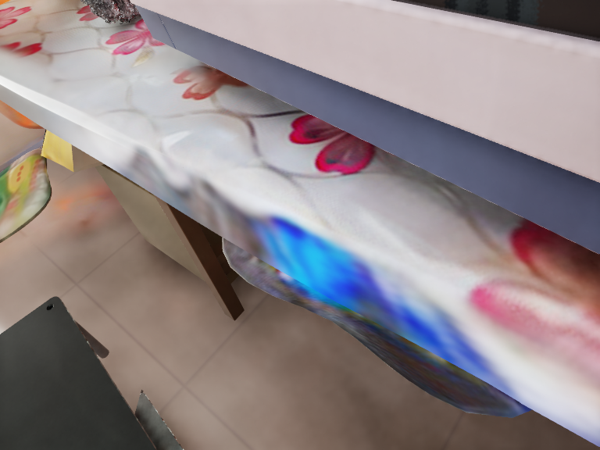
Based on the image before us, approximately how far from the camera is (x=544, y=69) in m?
0.107

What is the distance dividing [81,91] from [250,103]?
0.541 ft

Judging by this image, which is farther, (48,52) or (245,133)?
(48,52)

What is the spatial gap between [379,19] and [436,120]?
43 millimetres

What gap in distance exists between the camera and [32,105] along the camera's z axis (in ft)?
1.290

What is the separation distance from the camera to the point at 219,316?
3.430 feet

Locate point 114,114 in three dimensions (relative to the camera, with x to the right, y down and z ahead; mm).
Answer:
(-141, -84, 322)

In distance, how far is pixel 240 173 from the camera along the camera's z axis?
248 millimetres

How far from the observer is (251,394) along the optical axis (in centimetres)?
89.9

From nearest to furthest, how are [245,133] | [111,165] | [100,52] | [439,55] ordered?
[439,55] → [245,133] → [111,165] → [100,52]

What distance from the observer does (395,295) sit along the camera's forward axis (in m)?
0.198

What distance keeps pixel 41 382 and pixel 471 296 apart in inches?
27.02

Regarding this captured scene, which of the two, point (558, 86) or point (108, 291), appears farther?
point (108, 291)

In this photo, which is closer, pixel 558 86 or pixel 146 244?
pixel 558 86

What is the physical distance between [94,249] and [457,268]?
51.43 inches

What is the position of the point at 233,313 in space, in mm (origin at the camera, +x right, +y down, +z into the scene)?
(-158, 212, 1012)

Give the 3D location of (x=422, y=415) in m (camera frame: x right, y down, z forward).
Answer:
(0.234, 0.364, 0.811)

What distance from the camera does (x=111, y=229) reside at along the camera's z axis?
1.337 m

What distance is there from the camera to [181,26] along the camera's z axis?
0.282 meters

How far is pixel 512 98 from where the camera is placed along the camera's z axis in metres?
0.119

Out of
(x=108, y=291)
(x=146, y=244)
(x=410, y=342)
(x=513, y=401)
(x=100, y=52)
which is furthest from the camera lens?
(x=146, y=244)

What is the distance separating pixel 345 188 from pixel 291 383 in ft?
2.511

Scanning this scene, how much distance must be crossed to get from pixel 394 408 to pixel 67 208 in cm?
123.1
